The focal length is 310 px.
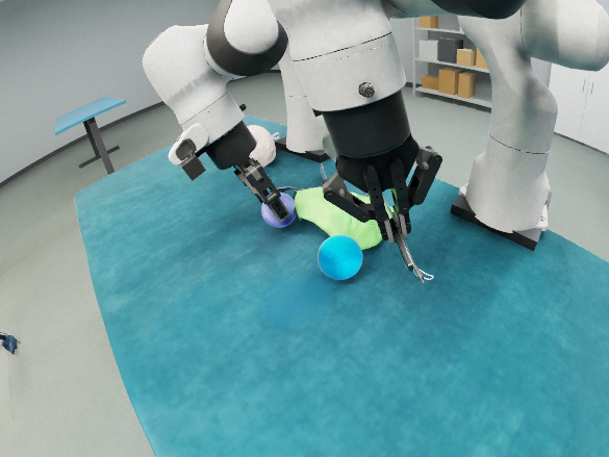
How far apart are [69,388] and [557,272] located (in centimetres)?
168.8

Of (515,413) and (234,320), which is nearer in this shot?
(515,413)

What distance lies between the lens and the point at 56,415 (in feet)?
2.811

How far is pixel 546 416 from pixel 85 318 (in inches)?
70.64

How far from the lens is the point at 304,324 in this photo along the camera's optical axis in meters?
0.382

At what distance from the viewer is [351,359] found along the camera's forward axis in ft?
1.099

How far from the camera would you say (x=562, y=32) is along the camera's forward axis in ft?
0.775

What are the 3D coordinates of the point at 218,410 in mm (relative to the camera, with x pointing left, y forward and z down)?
(94, 294, 201)

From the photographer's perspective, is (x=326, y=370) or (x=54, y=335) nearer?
(x=326, y=370)

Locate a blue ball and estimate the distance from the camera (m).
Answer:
(340, 253), 0.397 m

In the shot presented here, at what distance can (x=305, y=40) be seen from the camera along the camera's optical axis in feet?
0.660

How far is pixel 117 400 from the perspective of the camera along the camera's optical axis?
955 mm

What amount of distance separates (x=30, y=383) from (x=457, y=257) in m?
1.796

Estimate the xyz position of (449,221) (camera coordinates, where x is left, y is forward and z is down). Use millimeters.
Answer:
(-257, 513, -13)

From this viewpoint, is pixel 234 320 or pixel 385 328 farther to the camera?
pixel 234 320

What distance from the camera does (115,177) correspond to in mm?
847

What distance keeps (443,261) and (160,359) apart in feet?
1.392

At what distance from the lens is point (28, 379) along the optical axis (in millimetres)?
978
